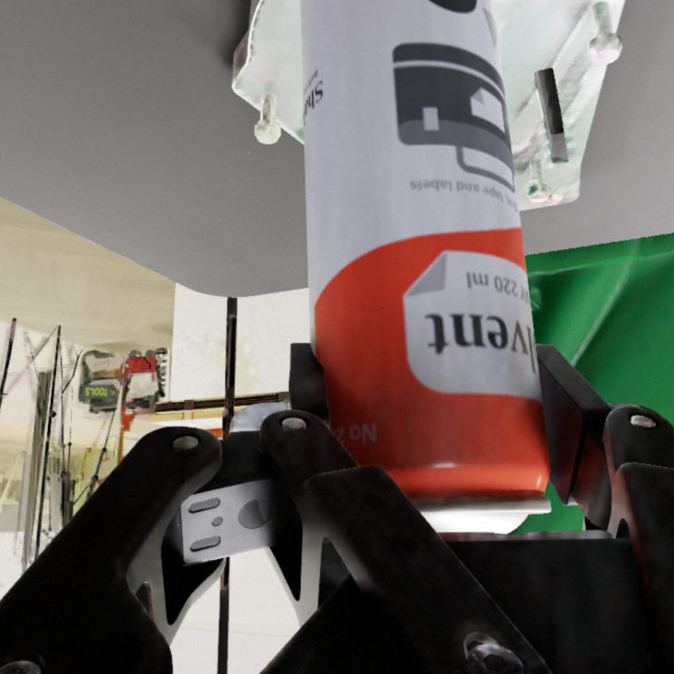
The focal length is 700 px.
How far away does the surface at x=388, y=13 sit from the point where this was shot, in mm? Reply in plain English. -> The range from the camera to the surface at x=388, y=13 is 161 millimetres.
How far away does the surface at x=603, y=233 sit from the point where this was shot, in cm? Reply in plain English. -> Seen from the camera, the surface at x=603, y=233 lies at a depth of 59.2 centimetres.
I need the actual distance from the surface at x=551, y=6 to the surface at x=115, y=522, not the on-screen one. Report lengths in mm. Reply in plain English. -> From the surface at x=551, y=6 to the surface at x=115, y=522 it is 290 millimetres.
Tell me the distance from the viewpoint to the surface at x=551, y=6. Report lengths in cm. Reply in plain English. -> The z-distance from the camera to the surface at x=551, y=6 is 29.9 centimetres.
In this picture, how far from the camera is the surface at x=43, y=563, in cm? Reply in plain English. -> The range from the camera to the surface at x=43, y=563 is 8.8 centimetres.
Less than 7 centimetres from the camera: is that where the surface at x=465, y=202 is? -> no
